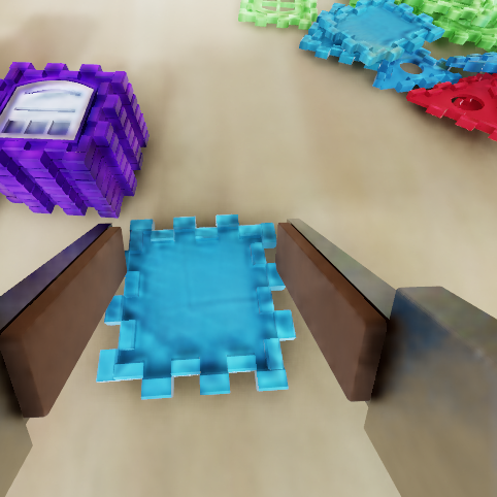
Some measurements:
**In which lateral direction, left or right, does the purple ridged block located at (120, 184) sit relative to the gripper?**
Hmm, left.

**What is the distance between the camera and the purple ridged block located at (120, 184)?**
That's 4.5 in.

**How much up-down offset separates the purple ridged block located at (120, 184) from the TCP's approach line in the tool frame?**
0.5 in up in the tool frame.

